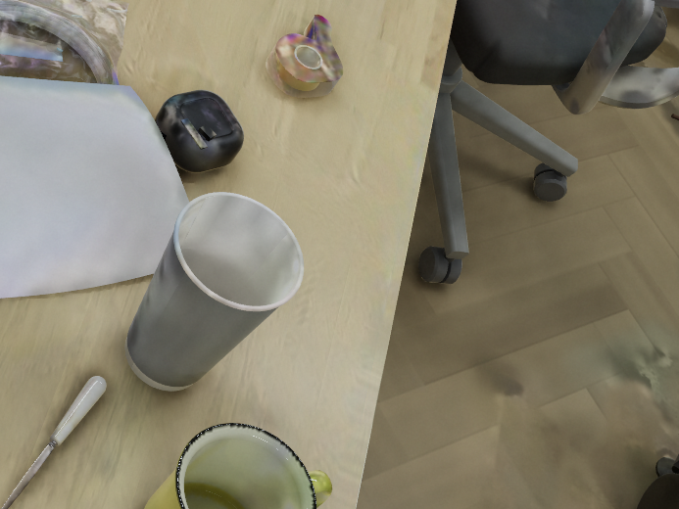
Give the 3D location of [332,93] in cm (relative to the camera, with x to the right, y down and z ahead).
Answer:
(-0.6, -14.1, 126.8)

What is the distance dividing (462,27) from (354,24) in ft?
1.699

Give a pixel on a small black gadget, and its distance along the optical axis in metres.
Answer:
(187, 138), 1.117 metres

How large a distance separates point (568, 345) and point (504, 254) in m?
0.173

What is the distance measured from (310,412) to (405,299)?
1073 mm

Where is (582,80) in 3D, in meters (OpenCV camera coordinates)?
(0.310, -0.222, 1.854)

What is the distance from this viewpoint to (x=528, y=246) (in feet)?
7.600

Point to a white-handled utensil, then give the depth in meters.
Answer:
(64, 427), 0.952 meters

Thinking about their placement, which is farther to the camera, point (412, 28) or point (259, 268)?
point (412, 28)

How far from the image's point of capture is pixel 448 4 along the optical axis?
55.75 inches

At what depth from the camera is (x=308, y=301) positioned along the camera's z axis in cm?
112.1

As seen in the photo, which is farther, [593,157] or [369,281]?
[593,157]

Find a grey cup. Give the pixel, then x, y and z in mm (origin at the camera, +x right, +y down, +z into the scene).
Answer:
[201,272], at (-96, 13, 1012)

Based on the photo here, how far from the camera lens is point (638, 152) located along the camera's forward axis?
2.589m

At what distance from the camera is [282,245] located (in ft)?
3.177

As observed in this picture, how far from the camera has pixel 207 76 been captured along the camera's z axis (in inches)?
47.57

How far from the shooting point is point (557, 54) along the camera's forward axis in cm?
184.3

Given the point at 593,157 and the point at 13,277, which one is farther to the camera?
the point at 593,157

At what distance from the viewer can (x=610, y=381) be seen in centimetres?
223.1

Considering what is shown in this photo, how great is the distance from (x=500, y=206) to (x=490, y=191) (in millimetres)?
30
